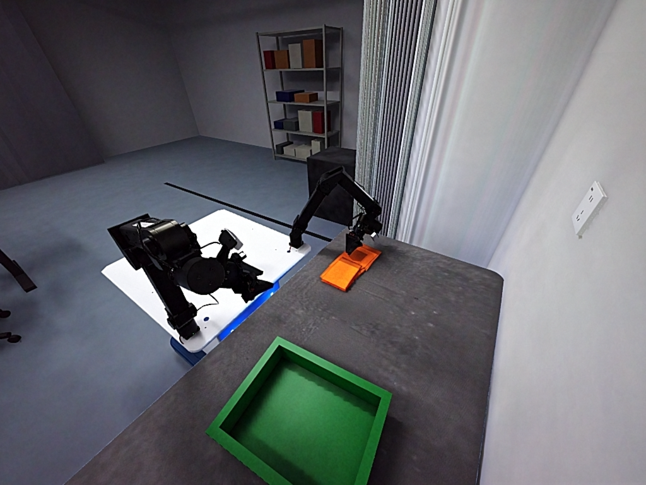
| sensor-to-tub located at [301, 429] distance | 62 centimetres |
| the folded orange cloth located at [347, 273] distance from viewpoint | 105 centimetres |
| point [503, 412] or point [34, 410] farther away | Point [34, 410] |
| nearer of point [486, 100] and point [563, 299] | Point [563, 299] |
